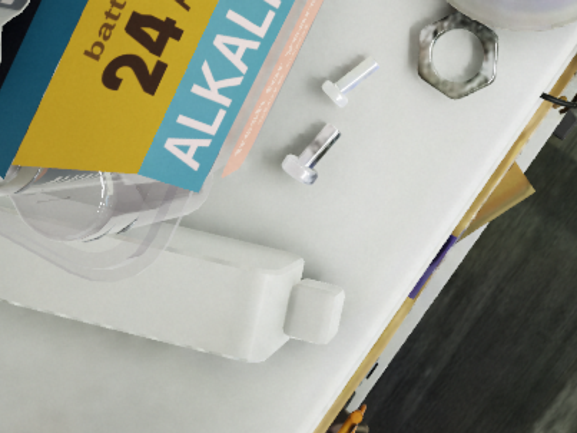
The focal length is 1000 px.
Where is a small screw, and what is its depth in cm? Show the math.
Position in the image: (340, 92)
Endpoints: (330, 98), (372, 56)
Apparent size = sqrt((372 - 330)**2 + (98 - 56)**2) = 59 px
Physical size ~ 1.1 cm
Distance from the camera = focal length * physical size / apparent size = 1000 * 1.1 / 59 = 18.6 cm
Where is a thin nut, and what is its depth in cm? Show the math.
Position in the image: (473, 83)
Endpoints: (418, 52), (498, 59)
Apparent size = sqrt((498 - 418)**2 + (59 - 52)**2) = 80 px
Physical size ~ 1.4 cm
Distance from the camera = focal length * physical size / apparent size = 1000 * 1.4 / 80 = 17.5 cm
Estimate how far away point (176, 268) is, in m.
0.17
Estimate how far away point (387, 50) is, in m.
0.18
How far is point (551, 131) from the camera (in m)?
1.34
